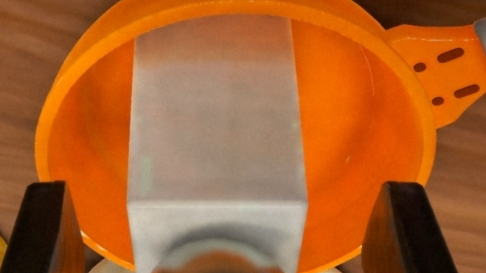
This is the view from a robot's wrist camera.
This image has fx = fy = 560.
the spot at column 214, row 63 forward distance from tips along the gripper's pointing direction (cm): 2.5
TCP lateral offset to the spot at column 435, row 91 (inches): 1.7 right
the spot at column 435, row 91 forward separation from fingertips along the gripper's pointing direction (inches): 0.9
